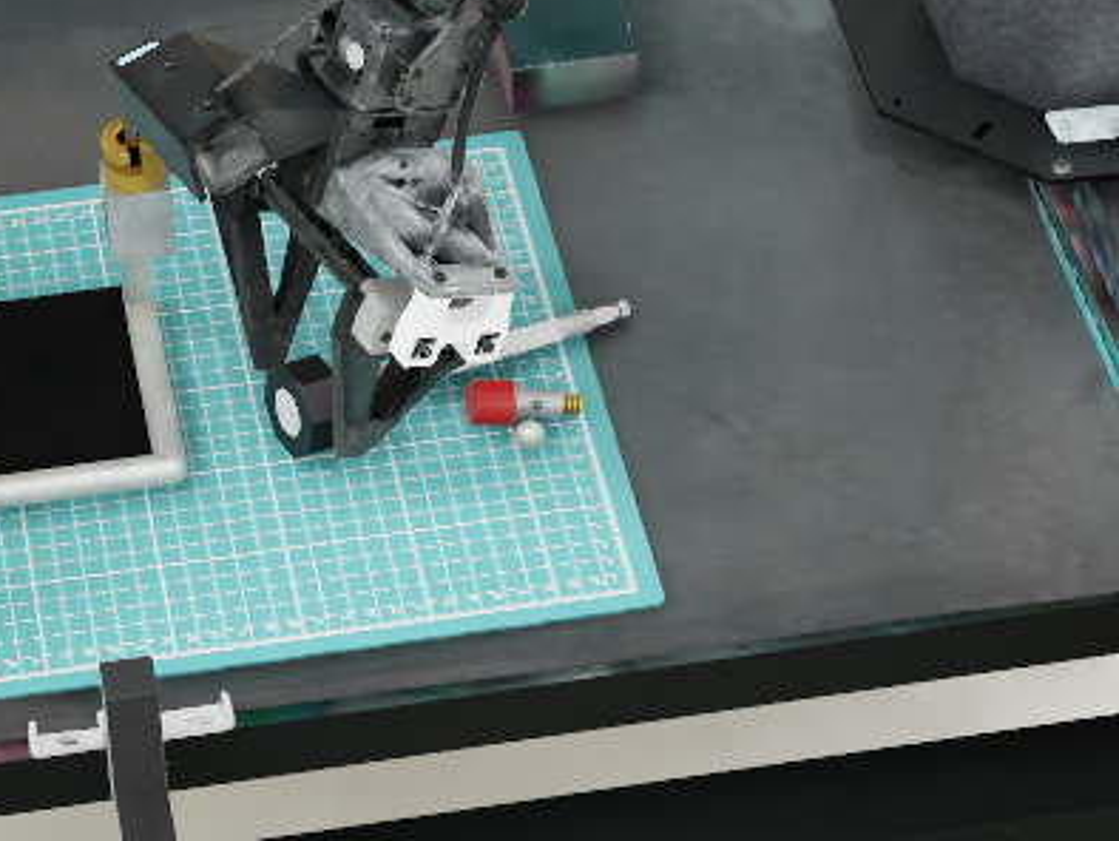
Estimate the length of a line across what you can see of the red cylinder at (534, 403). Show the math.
Real span ≈ 4.8 cm
Edges: (465, 403), (582, 403)
Apparent span = 582 − 465 = 117 px
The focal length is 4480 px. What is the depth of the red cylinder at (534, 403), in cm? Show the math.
Distance = focal length × real span ÷ apparent span = 4480 × 4.8 ÷ 117 = 183.8 cm
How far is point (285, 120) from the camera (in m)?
1.668
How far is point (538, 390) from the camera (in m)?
1.812
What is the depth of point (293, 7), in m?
2.038
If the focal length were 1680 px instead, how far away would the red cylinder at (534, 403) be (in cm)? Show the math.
Distance = focal length × real span ÷ apparent span = 1680 × 4.8 ÷ 117 = 68.9 cm
